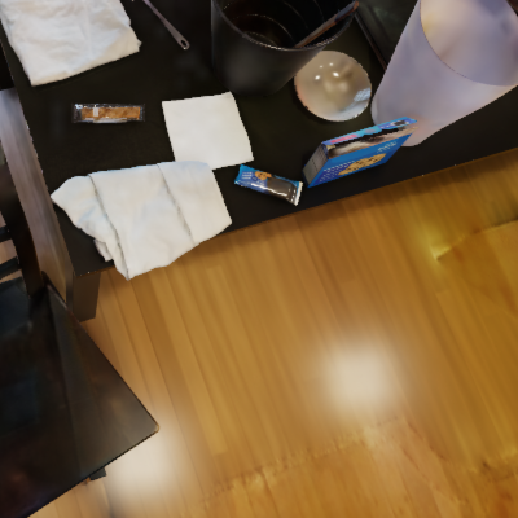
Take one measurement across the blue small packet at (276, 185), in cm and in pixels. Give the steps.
Physical size ≈ 13.5 cm
Edge pixels: (239, 173), (300, 193)
Size in pixels = √((300 − 239)² + (193 − 173)²) = 64 px
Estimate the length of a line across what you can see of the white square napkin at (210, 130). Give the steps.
Physical size ≈ 16.1 cm
Edge pixels: (169, 139), (242, 124)
Size in pixels = √((242 − 169)² + (139 − 124)²) = 75 px
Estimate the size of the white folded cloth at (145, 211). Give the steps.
Physical size ≈ 28.1 cm
Edge pixels: (86, 234), (217, 184)
Size in pixels = √((217 − 86)² + (234 − 184)²) = 140 px
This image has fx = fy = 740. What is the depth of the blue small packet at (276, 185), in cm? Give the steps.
Distance from the camera = focal length × physical size ÷ size in pixels = 740 × 13.5 ÷ 64 = 156.1 cm
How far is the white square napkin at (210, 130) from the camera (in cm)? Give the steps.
Distance from the camera = focal length × physical size ÷ size in pixels = 740 × 16.1 ÷ 75 = 158.9 cm
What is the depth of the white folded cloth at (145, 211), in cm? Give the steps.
Distance from the camera = focal length × physical size ÷ size in pixels = 740 × 28.1 ÷ 140 = 148.5 cm
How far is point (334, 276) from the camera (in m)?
2.320
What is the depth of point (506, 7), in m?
1.373
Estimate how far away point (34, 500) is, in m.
1.610
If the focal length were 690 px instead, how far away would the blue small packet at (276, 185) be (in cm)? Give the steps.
Distance from the camera = focal length × physical size ÷ size in pixels = 690 × 13.5 ÷ 64 = 145.5 cm
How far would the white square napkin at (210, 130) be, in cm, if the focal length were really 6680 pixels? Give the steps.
Distance from the camera = focal length × physical size ÷ size in pixels = 6680 × 16.1 ÷ 75 = 1434.0 cm
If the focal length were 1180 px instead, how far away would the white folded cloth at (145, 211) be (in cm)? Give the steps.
Distance from the camera = focal length × physical size ÷ size in pixels = 1180 × 28.1 ÷ 140 = 236.8 cm
